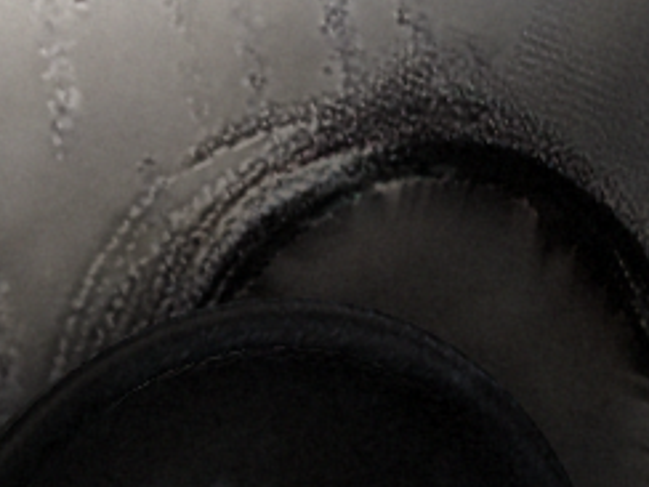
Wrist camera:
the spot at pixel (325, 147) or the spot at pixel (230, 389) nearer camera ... The spot at pixel (230, 389).
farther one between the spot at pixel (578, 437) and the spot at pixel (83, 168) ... The spot at pixel (578, 437).
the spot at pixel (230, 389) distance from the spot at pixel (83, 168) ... 4 cm.
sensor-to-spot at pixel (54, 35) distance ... 18 cm.
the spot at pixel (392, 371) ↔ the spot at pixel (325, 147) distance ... 4 cm.
